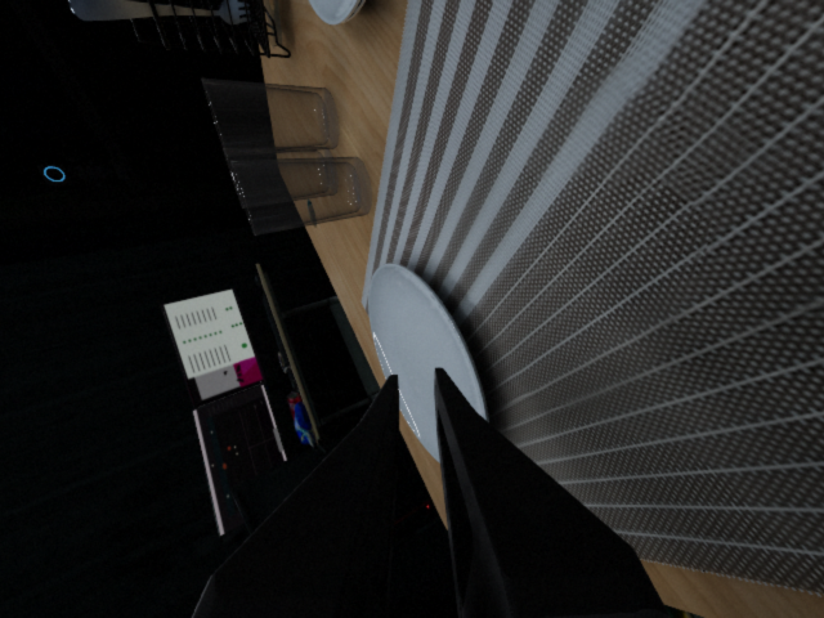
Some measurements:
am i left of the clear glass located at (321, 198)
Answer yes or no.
no
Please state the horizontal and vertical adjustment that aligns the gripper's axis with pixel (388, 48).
left: 1.4 cm; up: 13.4 cm
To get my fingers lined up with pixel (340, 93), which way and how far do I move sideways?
left: 6.7 cm
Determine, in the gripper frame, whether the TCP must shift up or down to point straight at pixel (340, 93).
up
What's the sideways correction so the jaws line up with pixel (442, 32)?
right: 1.7 cm
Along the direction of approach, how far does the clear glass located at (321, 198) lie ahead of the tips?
19.3 cm
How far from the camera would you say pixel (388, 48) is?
19.8 cm
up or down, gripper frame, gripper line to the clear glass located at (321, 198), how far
up: 3.5 cm
